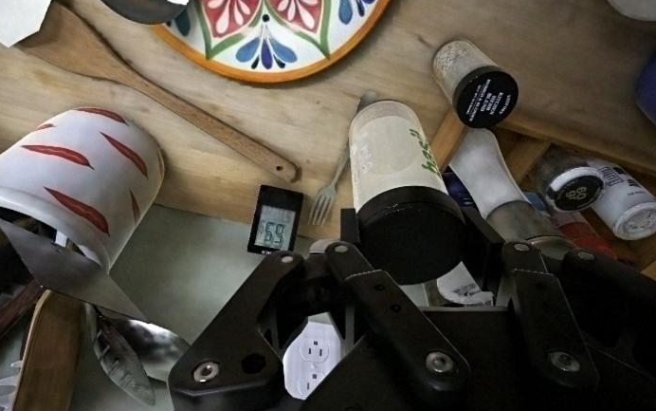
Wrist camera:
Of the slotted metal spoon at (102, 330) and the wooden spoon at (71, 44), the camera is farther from the wooden spoon.
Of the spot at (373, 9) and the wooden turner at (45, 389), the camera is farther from the spot at (373, 9).
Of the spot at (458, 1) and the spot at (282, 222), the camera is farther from the spot at (282, 222).
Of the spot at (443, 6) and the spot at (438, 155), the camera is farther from the spot at (438, 155).
